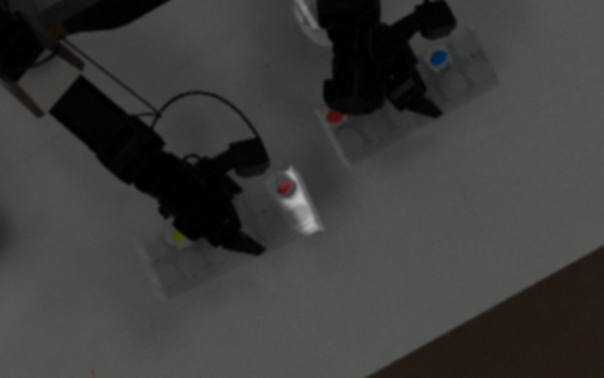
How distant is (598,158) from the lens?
3.91 meters

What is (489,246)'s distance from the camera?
12.842 feet

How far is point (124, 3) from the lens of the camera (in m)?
4.46

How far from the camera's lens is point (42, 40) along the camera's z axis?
368.5 cm

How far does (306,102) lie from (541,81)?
30.3 centimetres

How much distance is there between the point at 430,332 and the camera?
390.9 centimetres

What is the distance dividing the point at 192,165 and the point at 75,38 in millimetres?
335

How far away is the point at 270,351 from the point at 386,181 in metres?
0.26

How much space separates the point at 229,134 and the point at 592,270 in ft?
2.65

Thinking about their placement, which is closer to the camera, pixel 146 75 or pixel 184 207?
pixel 184 207

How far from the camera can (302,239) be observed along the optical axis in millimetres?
3954

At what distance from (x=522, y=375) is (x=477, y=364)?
2.68 inches

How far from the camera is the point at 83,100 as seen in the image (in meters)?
3.69

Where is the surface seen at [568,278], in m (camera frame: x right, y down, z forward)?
(0.395, 0.133, 4.577)

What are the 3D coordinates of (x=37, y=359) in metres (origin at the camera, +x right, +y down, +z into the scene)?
(-0.343, 0.221, 3.985)

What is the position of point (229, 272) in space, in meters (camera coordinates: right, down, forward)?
(-0.094, 0.107, 3.963)

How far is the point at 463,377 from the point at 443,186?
0.70 meters

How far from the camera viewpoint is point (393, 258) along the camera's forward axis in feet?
12.90

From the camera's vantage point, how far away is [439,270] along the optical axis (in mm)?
3920
